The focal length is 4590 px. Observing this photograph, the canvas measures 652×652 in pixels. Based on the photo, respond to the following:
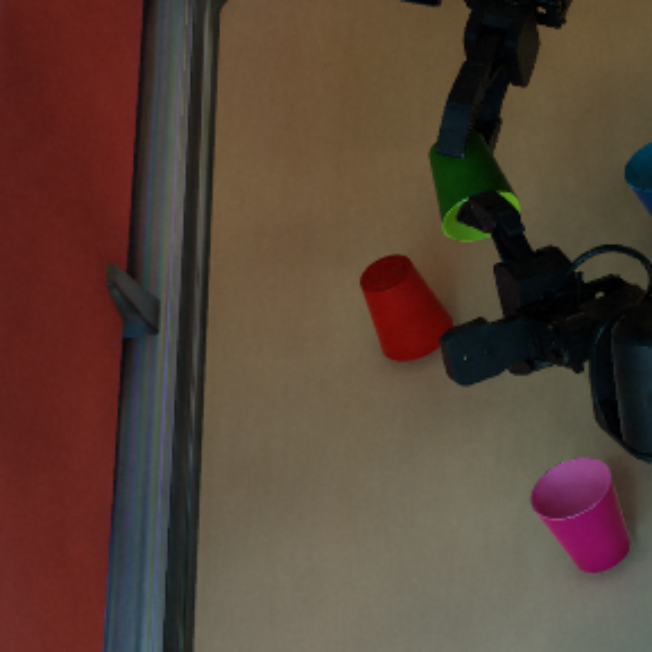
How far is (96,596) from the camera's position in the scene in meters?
4.217

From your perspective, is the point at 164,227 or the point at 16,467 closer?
the point at 16,467

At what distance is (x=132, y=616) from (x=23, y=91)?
55.7 centimetres

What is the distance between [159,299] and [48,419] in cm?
38.7

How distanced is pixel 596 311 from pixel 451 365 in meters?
0.135

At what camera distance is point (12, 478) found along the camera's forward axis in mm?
4096

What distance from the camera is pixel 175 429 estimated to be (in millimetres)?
4491

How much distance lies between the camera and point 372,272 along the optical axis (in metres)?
4.442

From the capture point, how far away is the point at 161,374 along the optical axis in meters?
4.514

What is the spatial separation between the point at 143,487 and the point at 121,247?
0.330 metres

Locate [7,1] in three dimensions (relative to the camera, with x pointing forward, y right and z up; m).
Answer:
(4.510, -0.312, 0.319)

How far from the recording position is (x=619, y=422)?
12.887 ft

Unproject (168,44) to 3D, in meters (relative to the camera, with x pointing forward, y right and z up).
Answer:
(4.938, -0.169, 0.303)

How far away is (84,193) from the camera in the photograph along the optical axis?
14.957 feet

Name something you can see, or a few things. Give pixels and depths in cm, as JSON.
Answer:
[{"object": "red plastic cup", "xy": [401, 304], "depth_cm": 442.0}, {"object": "pink plastic cup", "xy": [603, 535], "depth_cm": 408.6}]

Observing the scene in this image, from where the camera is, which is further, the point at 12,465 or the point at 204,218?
the point at 204,218

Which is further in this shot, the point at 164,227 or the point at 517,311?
the point at 164,227

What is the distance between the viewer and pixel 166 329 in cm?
456.7
